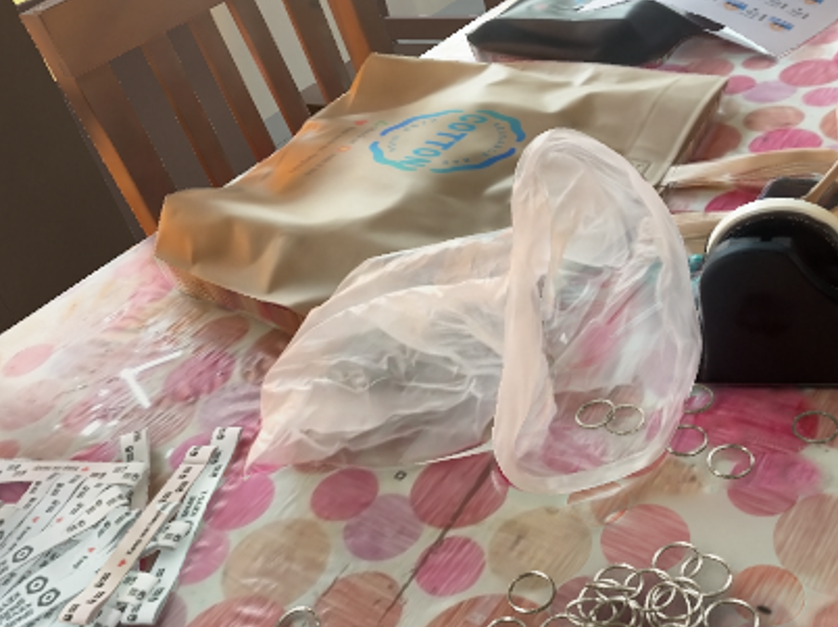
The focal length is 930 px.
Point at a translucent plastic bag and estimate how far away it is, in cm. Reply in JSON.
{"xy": [463, 363], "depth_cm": 51.7}
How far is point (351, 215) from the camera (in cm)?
74.4
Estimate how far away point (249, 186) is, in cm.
86.3
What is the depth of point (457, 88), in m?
0.916
